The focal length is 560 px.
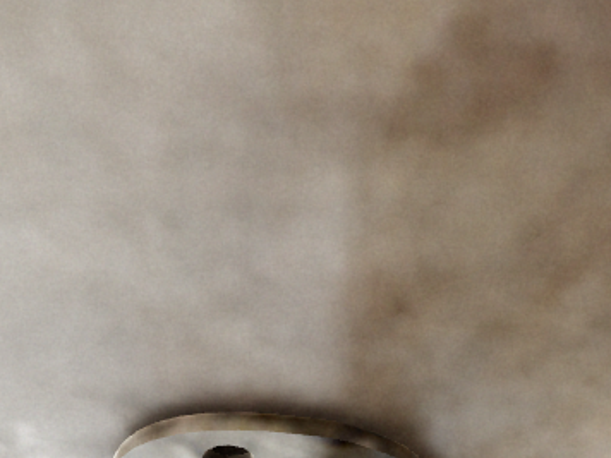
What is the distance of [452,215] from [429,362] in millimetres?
26

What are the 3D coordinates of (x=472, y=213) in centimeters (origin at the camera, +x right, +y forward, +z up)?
(1.9, 6.1, 0.2)

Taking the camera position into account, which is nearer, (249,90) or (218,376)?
(249,90)

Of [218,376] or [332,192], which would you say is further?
[218,376]

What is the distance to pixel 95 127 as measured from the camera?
0.182 ft

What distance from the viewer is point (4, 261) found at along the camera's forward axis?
67 mm

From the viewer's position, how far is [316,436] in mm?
82

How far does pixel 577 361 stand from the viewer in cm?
7.6

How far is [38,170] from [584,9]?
0.05 meters

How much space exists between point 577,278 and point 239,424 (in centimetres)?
5.1

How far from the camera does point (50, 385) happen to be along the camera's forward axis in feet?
0.27

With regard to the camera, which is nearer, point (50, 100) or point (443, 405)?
point (50, 100)

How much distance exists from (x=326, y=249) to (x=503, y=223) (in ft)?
0.07

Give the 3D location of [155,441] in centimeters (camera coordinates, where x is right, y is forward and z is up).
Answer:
(-2.2, 8.3, -3.1)

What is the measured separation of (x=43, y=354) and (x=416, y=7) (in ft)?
0.21

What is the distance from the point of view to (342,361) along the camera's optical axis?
7.7cm

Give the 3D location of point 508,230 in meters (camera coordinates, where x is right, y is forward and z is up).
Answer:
(0.023, 0.062, 0.000)

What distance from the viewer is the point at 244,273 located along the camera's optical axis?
0.07m

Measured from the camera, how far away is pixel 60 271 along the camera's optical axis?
0.221ft

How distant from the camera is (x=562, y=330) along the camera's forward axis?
7.2 centimetres
